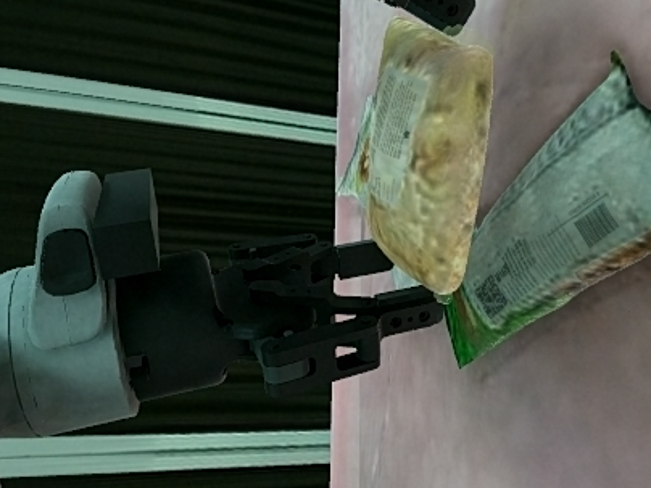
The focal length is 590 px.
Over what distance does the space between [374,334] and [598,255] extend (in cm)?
11.6

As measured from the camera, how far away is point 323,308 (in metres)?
0.309

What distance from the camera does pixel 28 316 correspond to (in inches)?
10.79

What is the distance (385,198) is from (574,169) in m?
0.096

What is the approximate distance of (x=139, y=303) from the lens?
11.43 inches

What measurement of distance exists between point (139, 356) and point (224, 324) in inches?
1.75

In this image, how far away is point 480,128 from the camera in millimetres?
277

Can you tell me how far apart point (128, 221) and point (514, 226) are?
0.687ft

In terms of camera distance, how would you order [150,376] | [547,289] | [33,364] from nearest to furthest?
1. [33,364]
2. [150,376]
3. [547,289]

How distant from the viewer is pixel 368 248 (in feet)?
1.250

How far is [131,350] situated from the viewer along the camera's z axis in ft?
0.940

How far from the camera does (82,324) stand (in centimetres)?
27.2

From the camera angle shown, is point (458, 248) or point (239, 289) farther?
point (239, 289)

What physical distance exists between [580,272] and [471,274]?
0.276ft

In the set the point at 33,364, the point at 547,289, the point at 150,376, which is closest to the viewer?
the point at 33,364

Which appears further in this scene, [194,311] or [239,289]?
[239,289]

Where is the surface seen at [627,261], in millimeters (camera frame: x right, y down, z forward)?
(145, 8, 288)

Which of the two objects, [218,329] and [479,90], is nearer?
[479,90]

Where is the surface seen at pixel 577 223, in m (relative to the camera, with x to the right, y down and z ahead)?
(0.126, -0.011, 0.297)

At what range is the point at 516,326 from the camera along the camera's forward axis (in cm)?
36.0

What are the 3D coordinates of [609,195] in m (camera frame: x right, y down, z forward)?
(0.135, -0.024, 0.283)

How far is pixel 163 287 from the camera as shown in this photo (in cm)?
29.6
